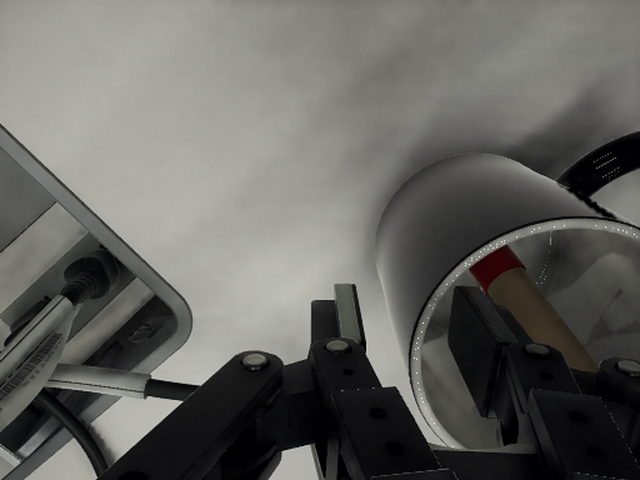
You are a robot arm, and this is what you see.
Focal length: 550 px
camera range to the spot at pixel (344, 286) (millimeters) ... 161
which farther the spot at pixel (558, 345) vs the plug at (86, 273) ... plug at (86, 273)
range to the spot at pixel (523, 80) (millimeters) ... 220
